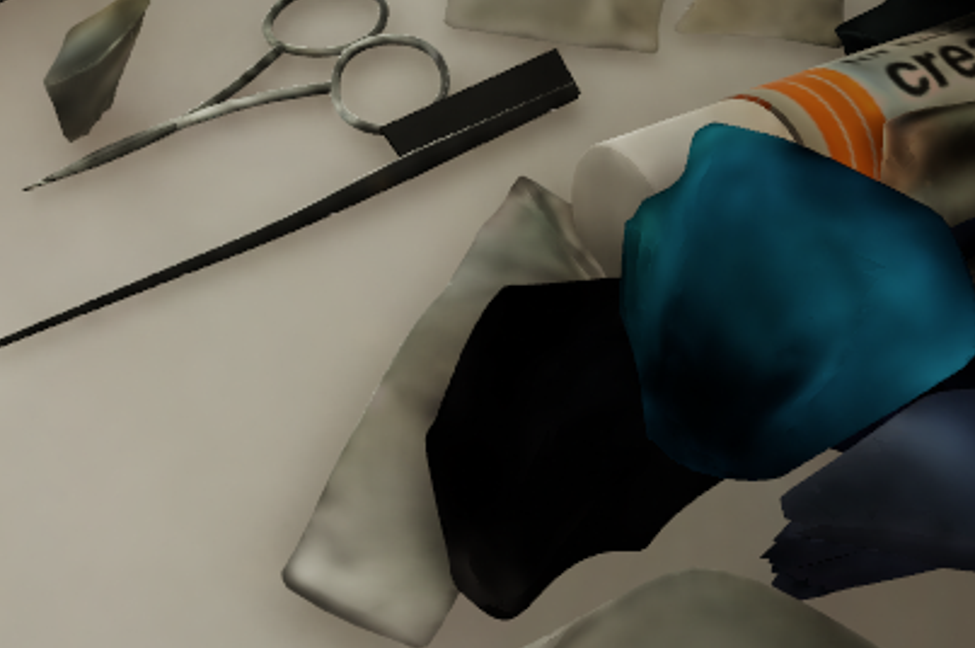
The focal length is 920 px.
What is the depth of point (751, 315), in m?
0.12
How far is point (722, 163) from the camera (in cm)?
12.7
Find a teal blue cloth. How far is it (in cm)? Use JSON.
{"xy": [860, 284], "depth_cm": 11.1}
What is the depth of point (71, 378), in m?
0.17
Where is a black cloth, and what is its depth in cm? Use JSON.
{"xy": [545, 366], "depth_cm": 14.5}
